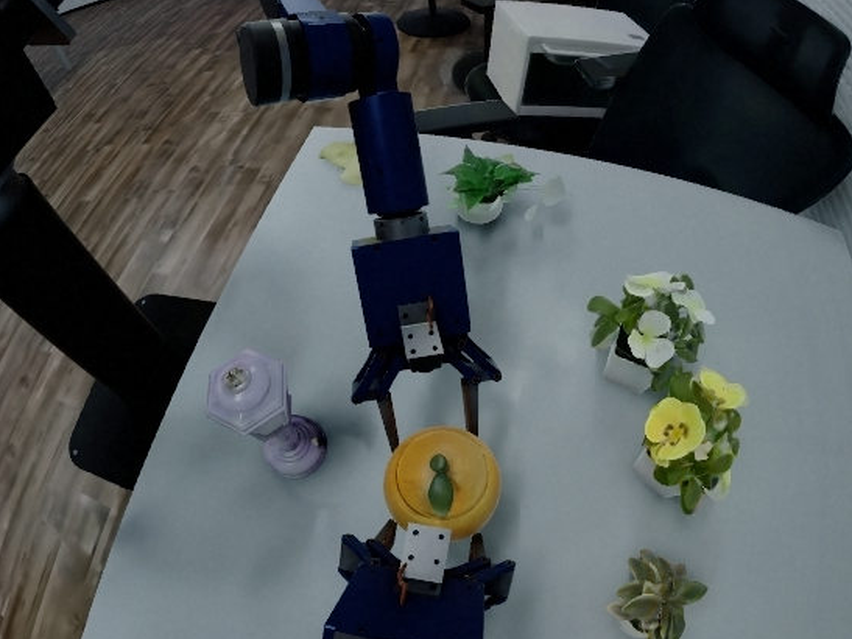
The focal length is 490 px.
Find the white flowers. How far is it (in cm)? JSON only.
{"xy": [644, 335], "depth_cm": 43.7}
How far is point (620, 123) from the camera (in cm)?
91.9
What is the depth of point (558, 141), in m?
1.146
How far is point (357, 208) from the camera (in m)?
0.720
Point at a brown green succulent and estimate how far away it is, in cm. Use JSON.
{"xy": [647, 617], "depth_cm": 34.6}
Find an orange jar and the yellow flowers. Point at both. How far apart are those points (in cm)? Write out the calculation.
Orange jar: pixel (474, 519), depth ≈ 36.3 cm
Yellow flowers: pixel (693, 468), depth ≈ 38.2 cm
Gap in the image plane ≈ 22.2 cm
Depth gap = 38.2 − 36.3 = 1.9 cm
Total distance = √(gap in the image plane² + depth gap²) = √(22.2² + 1.9²) = 22.3 cm
